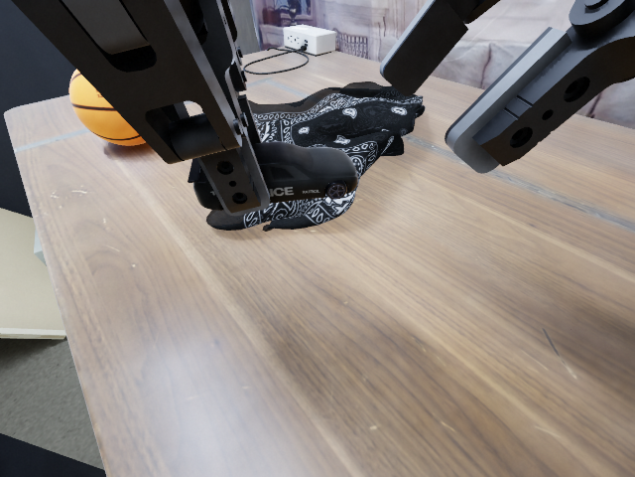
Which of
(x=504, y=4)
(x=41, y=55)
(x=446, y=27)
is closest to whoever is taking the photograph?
(x=446, y=27)

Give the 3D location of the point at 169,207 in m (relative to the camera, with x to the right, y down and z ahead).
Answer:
(-0.174, -0.037, 0.359)

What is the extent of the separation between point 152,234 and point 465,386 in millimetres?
320

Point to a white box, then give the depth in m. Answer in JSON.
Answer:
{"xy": [319, 40], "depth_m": 0.779}

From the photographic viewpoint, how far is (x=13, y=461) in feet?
1.57

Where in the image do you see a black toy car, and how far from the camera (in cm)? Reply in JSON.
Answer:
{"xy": [300, 165], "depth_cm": 14.9}

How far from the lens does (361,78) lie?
2.197 ft

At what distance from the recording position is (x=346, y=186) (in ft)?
0.52

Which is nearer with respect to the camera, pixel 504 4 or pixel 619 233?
pixel 619 233

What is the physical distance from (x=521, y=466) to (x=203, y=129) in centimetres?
24.0

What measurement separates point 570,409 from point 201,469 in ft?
0.77

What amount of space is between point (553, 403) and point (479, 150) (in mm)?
198

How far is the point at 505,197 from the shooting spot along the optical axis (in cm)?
35.7

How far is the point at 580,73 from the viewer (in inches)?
3.08

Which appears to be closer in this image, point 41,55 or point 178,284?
point 178,284

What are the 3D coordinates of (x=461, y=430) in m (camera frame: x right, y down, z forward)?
(0.090, 0.120, 0.190)

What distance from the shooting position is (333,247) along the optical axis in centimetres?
30.5

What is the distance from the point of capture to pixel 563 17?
0.47 meters

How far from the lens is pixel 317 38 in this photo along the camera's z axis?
770mm
